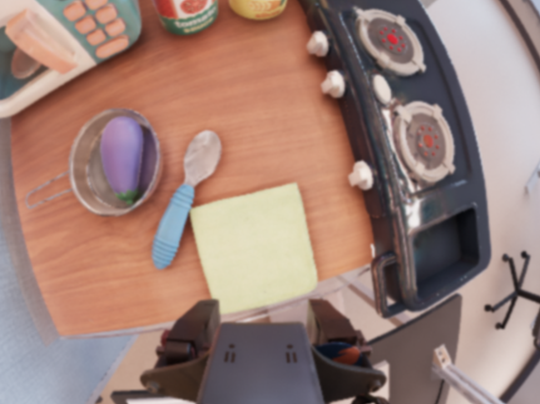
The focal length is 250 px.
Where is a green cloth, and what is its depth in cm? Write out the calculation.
Pixel: (253, 269)
Endpoints: (242, 195), (268, 305)
Apparent span = √((268 - 242)² + (305 - 195)²) = 113 px
Real span ≈ 10.7 cm
Depth = focal length × real span / apparent span = 250 × 10.7 / 113 = 23.7 cm
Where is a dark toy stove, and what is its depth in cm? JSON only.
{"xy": [445, 222], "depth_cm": 24.0}
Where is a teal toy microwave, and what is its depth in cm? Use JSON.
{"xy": [44, 49], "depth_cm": 11.9}
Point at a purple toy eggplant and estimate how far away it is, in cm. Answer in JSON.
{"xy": [119, 139], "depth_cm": 17.5}
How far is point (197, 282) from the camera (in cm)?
22.8
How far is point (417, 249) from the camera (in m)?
0.237
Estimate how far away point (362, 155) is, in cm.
21.3
